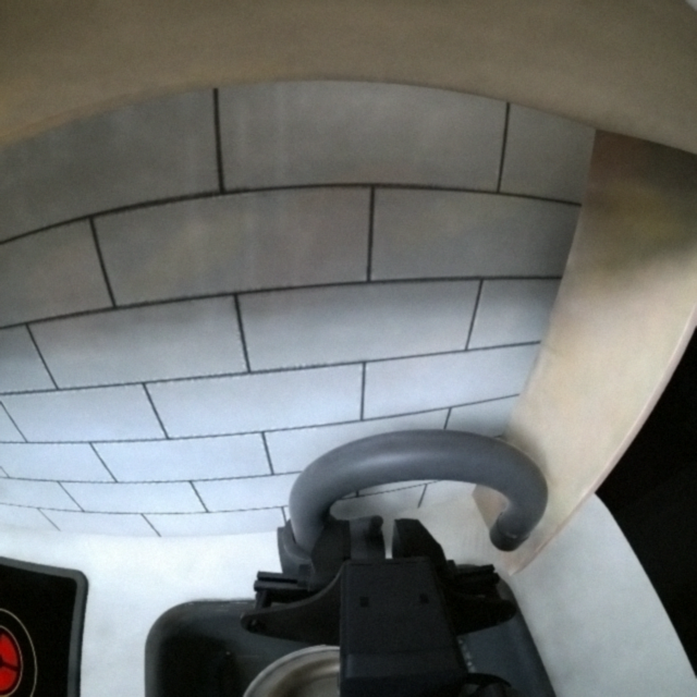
### Does the point at x=486, y=630 appear deeper in the image than the tap spout at x=432, y=453? Format: JSON
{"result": true}

### How far is the tap spout at x=432, y=453 located from the point at x=486, y=630 in cm? Format: JSON
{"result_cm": 17.9}

### Work out which of the point at x=310, y=95 and the point at x=408, y=279 is closer to the camera. Format: JSON
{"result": "point at x=310, y=95"}

### Estimate the camera's range to the point at x=117, y=410. Answer in cm. Format: JSON
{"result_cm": 14.3}

